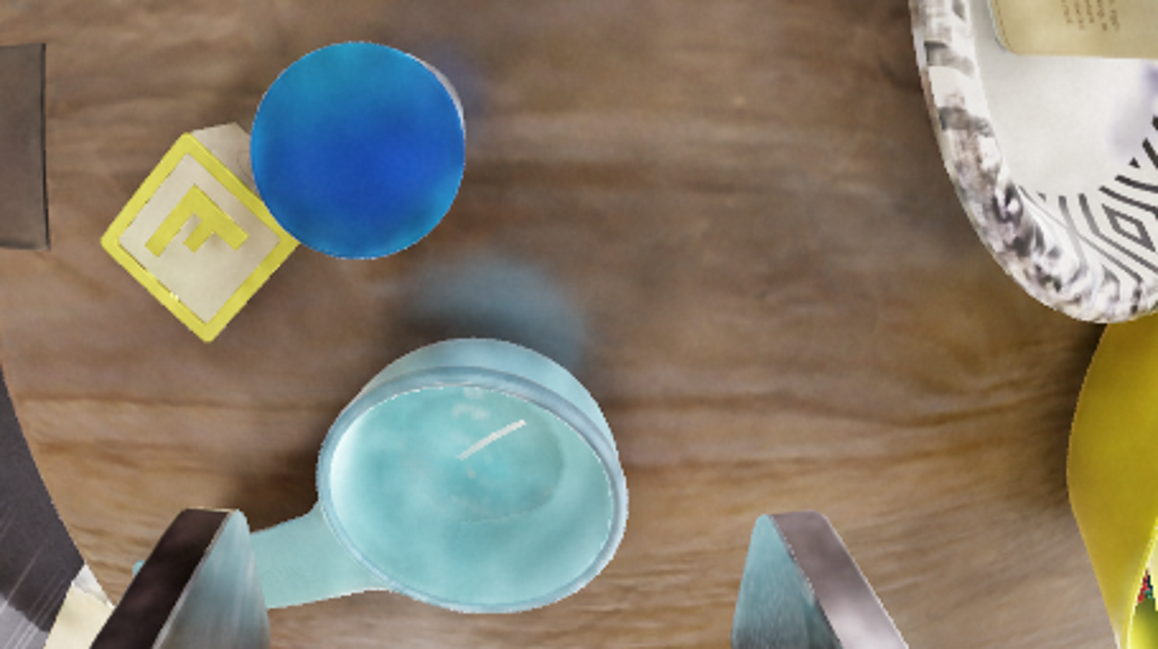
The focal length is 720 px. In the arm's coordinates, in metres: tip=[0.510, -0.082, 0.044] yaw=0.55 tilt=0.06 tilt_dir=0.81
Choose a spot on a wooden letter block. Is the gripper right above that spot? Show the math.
Wooden letter block: at (171, 235)
Going straight down, the gripper lands at: (484, 384)
Offset right in the image ≈ -0.056 m
Offset up in the image ≈ 0.025 m
Image right, in the arm's axes = (cos(yaw), sin(yaw)) = (cos(0.55), sin(0.55)) = (0.853, 0.523)
Image up, in the arm's axes = (-sin(yaw), cos(yaw)) = (-0.523, 0.853)
Move = offset right · image right + offset up · image up = -0.056 · (0.853, 0.523) + 0.025 · (-0.523, 0.853) = (-0.061, -0.008) m
Goal = tip + move = (0.510, -0.082) + (-0.061, -0.008) = (0.449, -0.090) m
Distance to move = √((-0.061)² + (-0.008)²) = 0.062 m
Lined up (within 0.02 m)? 0.062 ≥ 0.02, so no
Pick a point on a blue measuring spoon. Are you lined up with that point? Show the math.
Blue measuring spoon: at (477, 423)
Going straight down, the gripper lands at: (484, 384)
Offset right in the image ≈ 0.000 m
Offset up in the image ≈ -0.027 m
Image right, in the arm's axes = (cos(yaw), sin(yaw)) = (cos(0.55), sin(0.55)) = (0.853, 0.523)
Image up, in the arm's axes = (-sin(yaw), cos(yaw)) = (-0.523, 0.853)
Move = offset right · image right + offset up · image up = 0.000 · (0.853, 0.523) + (-0.027) · (-0.523, 0.853) = (0.014, -0.023) m
Goal = tip + move = (0.510, -0.082) + (0.014, -0.023) = (0.524, -0.105) m
Distance to move = √(0.014² + (-0.023)²) = 0.027 m
Lined up (within 0.02 m)? 0.027 ≥ 0.02, so no
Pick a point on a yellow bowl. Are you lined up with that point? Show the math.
Yellow bowl: at (1113, 433)
Going straight down, the gripper lands at: (484, 384)
Offset right in the image ≈ 0.176 m
Offset up in the image ≈ -0.035 m
Image right, in the arm's axes = (cos(yaw), sin(yaw)) = (cos(0.55), sin(0.55)) = (0.853, 0.523)
Image up, in the arm's axes = (-sin(yaw), cos(yaw)) = (-0.523, 0.853)
Move = offset right · image right + offset up · image up = 0.176 · (0.853, 0.523) + (-0.035) · (-0.523, 0.853) = (0.168, 0.062) m
Goal = tip + move = (0.510, -0.082) + (0.168, 0.062) = (0.678, -0.020) m
Distance to move = √(0.168² + 0.062²) = 0.179 m
Lined up (within 0.02 m)? 0.179 ≥ 0.02, so no
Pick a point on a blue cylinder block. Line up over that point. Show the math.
Blue cylinder block: at (362, 133)
Going straight down, the gripper lands at: (484, 384)
Offset right in the image ≈ -0.016 m
Offset up in the image ≈ 0.045 m
Image right, in the arm's axes = (cos(yaw), sin(yaw)) = (cos(0.55), sin(0.55)) = (0.853, 0.523)
Image up, in the arm's axes = (-sin(yaw), cos(yaw)) = (-0.523, 0.853)
Move = offset right · image right + offset up · image up = -0.016 · (0.853, 0.523) + 0.045 · (-0.523, 0.853) = (-0.037, 0.030) m
Goal = tip + move = (0.510, -0.082) + (-0.037, 0.030) = (0.473, -0.052) m
Distance to move = √((-0.037)² + 0.030²) = 0.048 m
Already lined up (within 0.02 m)? 0.048 ≥ 0.02, so no
